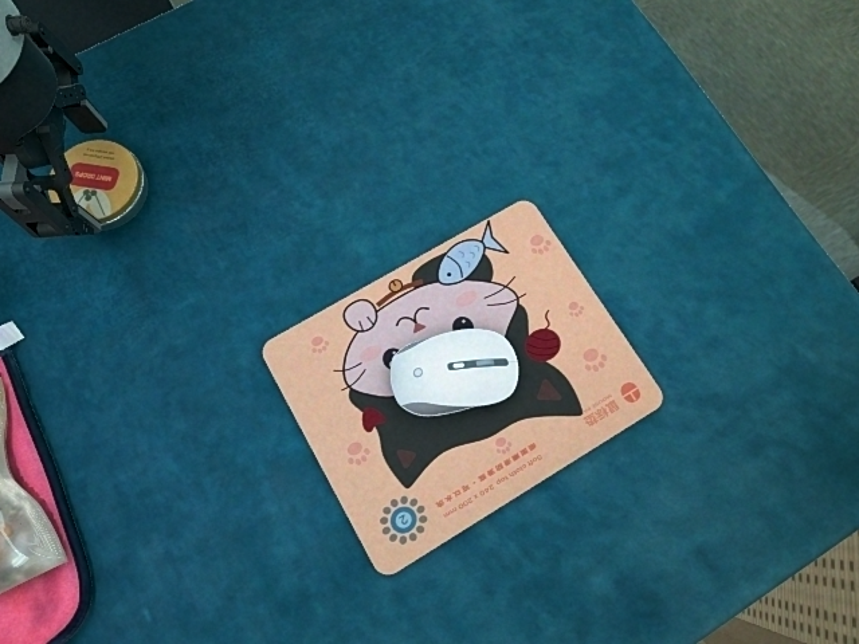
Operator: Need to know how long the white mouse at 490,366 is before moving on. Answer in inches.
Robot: 3.9
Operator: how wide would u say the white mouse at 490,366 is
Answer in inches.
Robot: 2.4
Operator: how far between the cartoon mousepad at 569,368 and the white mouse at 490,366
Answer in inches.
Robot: 2.7
